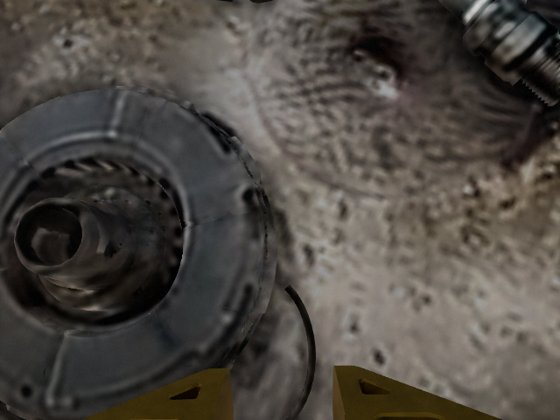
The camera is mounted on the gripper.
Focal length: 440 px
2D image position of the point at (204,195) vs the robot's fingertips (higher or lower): higher
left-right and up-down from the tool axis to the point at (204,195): left 2.3 cm and up 1.9 cm
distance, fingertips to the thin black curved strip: 4.4 cm
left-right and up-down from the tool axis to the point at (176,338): left 3.0 cm and down 1.5 cm
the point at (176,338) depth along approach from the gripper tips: 3.0 cm
